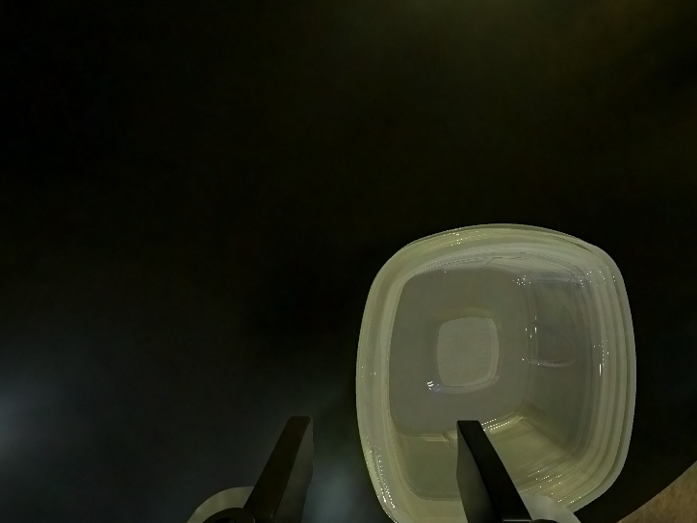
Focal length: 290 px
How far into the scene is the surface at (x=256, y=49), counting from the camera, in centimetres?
19.2 centimetres
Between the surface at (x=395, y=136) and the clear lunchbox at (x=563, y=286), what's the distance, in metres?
0.163 metres
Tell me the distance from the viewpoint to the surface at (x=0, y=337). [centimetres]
18.2 centimetres
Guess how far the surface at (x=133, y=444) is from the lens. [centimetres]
19.2 centimetres
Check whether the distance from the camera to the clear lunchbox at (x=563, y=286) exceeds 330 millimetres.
no
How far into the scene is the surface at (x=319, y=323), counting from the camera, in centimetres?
20.4 centimetres
